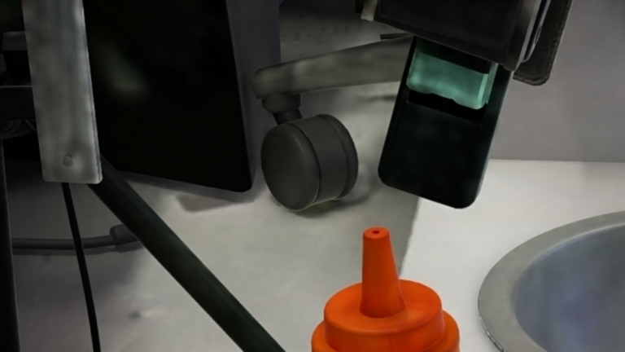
The camera sees the point at column 407, row 244 at a depth of 0.85 metres.
Comparing the point at column 529, row 323 and the point at column 186, row 151, the smaller distance from the camera belongs to the point at column 529, row 323.
Along the camera's viewing axis, the grey chair at pixel column 320, row 158 is 2.04 metres out.
The distance between the lens and the point at column 96, row 10 is 2.05 metres.
From the lens, the point at column 439, row 229 is about 0.86 metres away.
